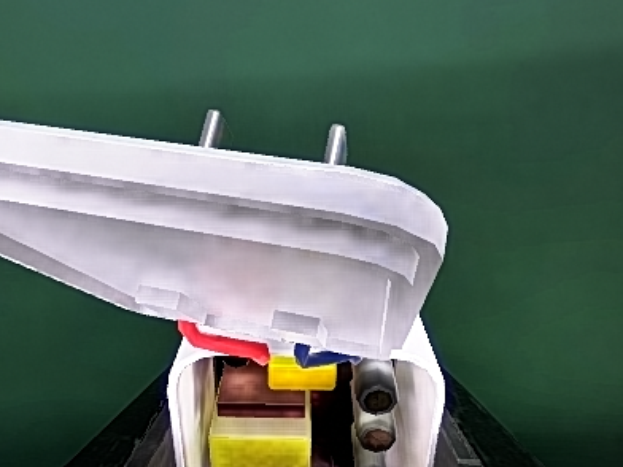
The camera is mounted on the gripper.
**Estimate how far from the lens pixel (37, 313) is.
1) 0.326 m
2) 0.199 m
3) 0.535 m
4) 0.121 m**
4)

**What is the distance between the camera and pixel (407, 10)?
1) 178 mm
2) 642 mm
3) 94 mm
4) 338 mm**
3)

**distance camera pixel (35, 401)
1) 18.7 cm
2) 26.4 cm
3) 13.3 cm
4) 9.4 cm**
3)

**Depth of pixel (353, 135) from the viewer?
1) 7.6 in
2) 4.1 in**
2)

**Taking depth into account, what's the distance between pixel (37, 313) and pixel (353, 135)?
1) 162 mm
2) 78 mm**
2)

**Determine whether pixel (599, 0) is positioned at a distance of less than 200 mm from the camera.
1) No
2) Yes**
2)

